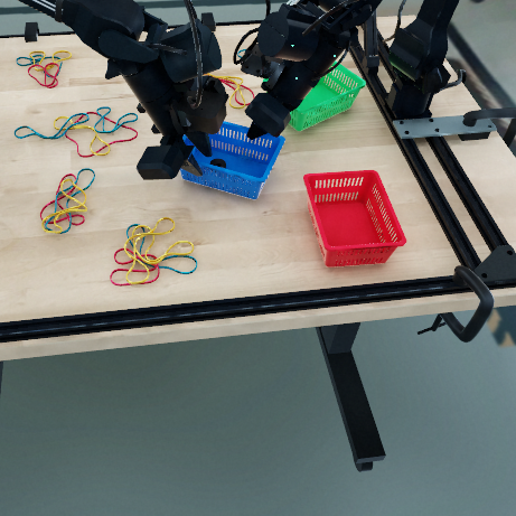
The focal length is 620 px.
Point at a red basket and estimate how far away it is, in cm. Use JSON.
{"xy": [350, 232], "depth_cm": 93.2}
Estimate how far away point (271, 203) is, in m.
0.974
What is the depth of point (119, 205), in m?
0.966
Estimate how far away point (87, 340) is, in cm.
81.1
